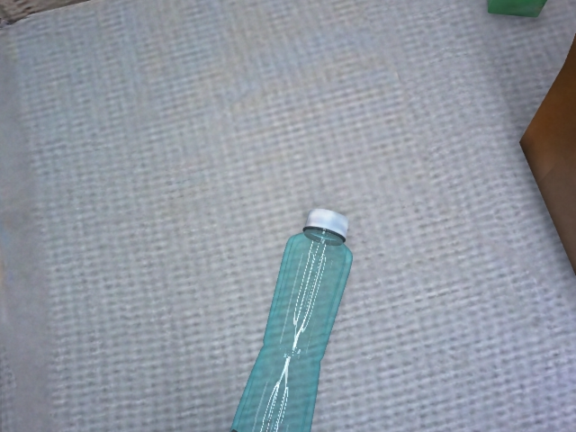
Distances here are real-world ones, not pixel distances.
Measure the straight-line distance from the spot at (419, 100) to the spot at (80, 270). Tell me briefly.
Around 14.7 in.
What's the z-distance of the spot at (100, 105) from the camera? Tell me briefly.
24.3 in, roughly.
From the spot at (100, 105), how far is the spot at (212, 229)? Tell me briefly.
7.3 in
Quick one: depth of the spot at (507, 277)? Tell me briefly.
21.2 in, roughly.
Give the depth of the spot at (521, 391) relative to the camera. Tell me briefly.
About 20.1 in.
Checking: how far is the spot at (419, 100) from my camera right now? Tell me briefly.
Maybe 23.4 in.
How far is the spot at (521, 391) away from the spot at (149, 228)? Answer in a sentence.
I'd say 14.5 in.
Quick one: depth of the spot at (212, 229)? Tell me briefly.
Approximately 22.5 in.
